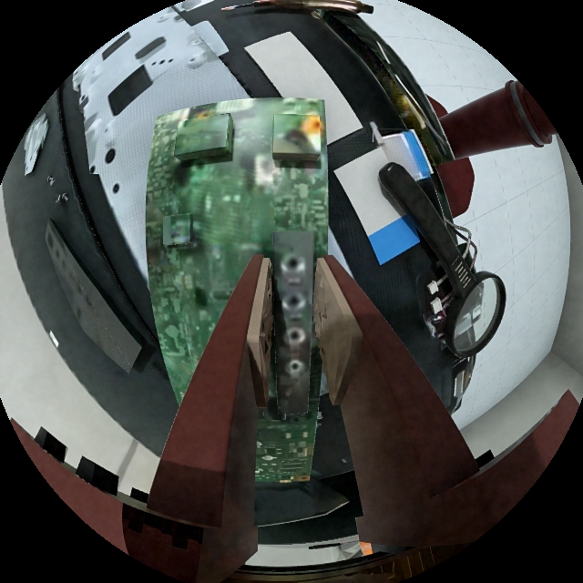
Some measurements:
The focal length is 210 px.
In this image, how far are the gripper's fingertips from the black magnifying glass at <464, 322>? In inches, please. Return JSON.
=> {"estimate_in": 5.8}
